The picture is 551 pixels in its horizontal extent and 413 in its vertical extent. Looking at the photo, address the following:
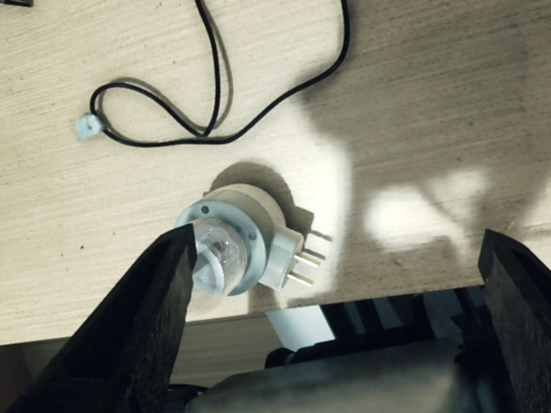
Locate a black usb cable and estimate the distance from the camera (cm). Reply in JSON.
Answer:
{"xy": [91, 126], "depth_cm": 31.1}

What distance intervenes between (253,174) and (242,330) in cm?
98.5

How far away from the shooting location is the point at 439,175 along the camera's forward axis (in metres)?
0.265

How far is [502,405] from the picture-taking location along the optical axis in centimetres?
28.2

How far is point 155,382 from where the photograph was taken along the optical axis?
9.1cm

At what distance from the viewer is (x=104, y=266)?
1.136ft

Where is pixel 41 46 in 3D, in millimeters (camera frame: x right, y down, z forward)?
(-150, -103, 314)

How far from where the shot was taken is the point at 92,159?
326 mm

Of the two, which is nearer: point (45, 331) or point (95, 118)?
point (95, 118)

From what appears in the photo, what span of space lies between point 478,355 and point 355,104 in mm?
164

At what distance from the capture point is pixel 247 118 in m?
0.288

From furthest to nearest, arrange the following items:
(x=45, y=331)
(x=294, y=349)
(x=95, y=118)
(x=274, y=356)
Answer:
(x=294, y=349)
(x=274, y=356)
(x=45, y=331)
(x=95, y=118)

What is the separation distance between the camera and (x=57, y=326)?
37.3 centimetres

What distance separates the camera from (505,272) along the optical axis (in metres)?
0.102

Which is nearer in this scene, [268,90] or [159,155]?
[268,90]

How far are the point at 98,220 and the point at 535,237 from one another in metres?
0.276

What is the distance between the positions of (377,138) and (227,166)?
3.67 inches

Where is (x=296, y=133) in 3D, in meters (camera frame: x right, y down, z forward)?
(0.013, -0.043, 0.282)
